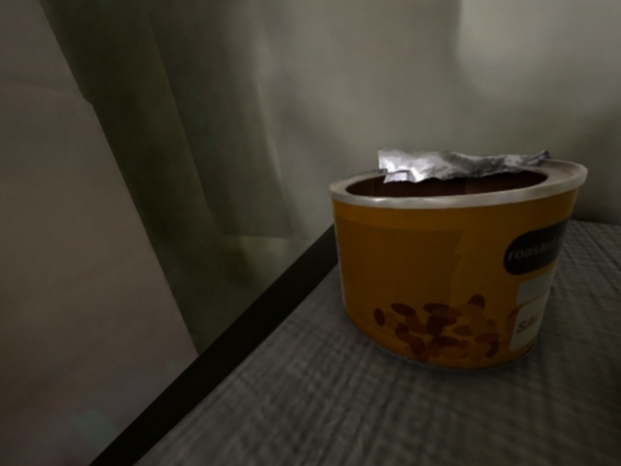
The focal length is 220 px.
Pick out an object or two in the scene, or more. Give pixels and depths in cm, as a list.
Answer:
- food cup [460, 302]: 6.4 cm

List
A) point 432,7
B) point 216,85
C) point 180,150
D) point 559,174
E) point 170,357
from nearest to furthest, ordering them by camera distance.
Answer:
point 559,174 → point 432,7 → point 170,357 → point 216,85 → point 180,150

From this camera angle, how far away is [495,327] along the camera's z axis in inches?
2.61

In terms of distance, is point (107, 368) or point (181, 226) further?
point (181, 226)

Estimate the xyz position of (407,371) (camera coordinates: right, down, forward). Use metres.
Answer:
(0.035, 0.049, 0.077)

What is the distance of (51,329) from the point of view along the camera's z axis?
143mm

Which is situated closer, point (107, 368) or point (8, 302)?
point (8, 302)

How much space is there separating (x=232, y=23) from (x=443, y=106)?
230 mm

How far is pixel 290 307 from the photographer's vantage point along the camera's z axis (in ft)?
0.408

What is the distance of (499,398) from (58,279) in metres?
0.231

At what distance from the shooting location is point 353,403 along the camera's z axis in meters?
0.071

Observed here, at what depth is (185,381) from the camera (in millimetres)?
91

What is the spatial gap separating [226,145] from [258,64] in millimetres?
104

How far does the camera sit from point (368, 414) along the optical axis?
0.067 metres

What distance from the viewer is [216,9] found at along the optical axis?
23.6 cm

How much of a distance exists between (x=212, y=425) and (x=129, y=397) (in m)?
0.170

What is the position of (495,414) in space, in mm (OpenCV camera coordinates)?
(54, 52, 62)

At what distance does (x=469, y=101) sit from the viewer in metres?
0.170
